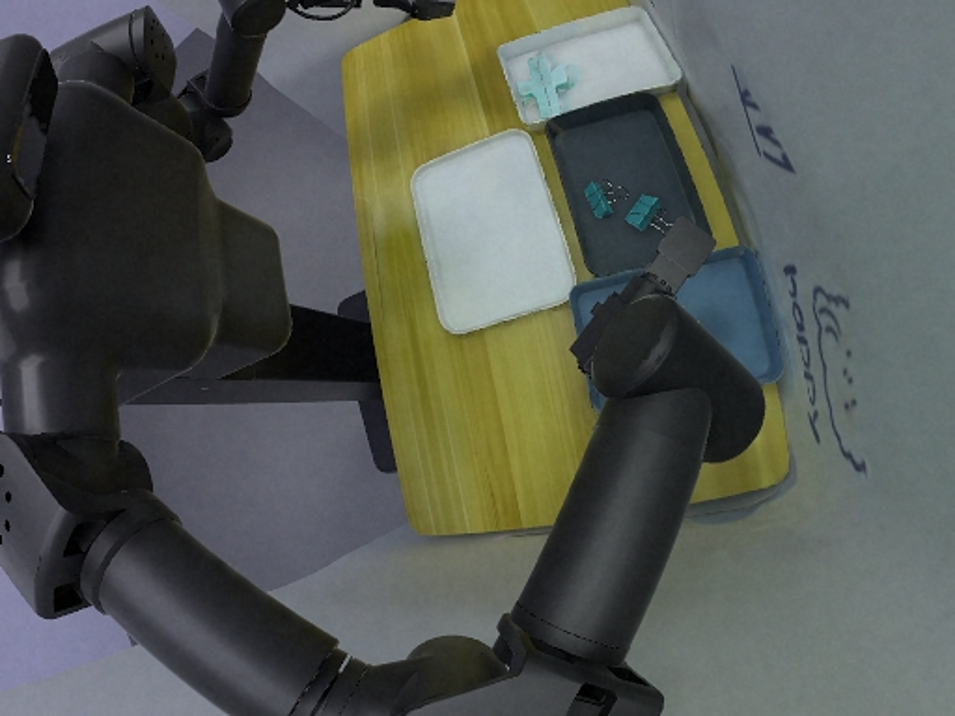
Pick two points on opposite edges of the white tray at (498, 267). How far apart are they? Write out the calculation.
True span: about 22.1 cm
Edges: (423, 250), (555, 210)
Span in the image = sqrt((555 - 423)^2 + (250 - 210)^2) = 138 px
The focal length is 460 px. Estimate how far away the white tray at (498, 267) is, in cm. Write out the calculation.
Distance from the camera = focal length * true span / span in the image = 460 * 22.1 / 138 = 73.7 cm
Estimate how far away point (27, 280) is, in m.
0.19
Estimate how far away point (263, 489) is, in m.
1.79
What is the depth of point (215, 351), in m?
0.44
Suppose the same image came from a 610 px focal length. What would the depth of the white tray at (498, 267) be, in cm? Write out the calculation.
Distance from the camera = focal length * true span / span in the image = 610 * 22.1 / 138 = 97.7 cm
